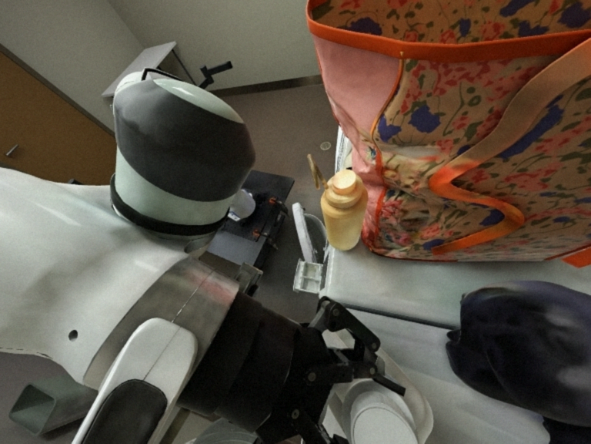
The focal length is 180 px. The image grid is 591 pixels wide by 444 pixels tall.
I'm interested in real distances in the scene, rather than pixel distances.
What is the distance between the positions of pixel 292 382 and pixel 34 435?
166.3cm

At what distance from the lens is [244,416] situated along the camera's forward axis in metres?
0.113

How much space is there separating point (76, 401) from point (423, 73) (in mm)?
1862

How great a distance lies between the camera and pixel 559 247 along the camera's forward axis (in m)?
0.344

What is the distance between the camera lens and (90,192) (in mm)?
154

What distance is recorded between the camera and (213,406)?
10.8 centimetres

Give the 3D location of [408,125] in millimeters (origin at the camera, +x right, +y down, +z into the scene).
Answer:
(150, -128, 246)

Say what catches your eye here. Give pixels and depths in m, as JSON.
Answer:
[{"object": "yellow water bottle", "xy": [346, 226], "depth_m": 0.371}]

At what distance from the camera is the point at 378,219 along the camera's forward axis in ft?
1.379

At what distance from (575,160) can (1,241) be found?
48.9 cm

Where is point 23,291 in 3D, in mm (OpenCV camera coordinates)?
(-128, 33, 87)

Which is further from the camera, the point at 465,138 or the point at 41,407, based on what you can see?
the point at 41,407

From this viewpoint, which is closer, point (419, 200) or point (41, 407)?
point (419, 200)

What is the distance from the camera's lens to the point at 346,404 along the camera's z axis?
0.168 m

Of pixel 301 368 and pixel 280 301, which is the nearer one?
pixel 301 368

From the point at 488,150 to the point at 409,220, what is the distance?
182 millimetres

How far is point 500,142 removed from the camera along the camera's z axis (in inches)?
8.18

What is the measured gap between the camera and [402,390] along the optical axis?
16.6 cm
